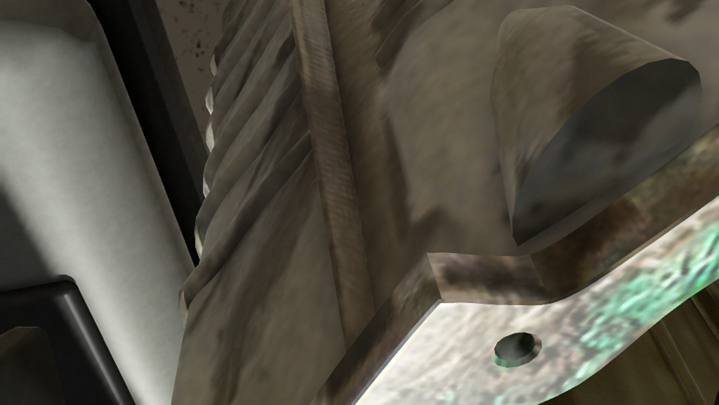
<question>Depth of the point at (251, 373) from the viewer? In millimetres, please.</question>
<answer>204 millimetres</answer>
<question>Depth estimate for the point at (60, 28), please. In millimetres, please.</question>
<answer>340 millimetres</answer>
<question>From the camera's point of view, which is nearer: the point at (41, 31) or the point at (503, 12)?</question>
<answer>the point at (503, 12)</answer>
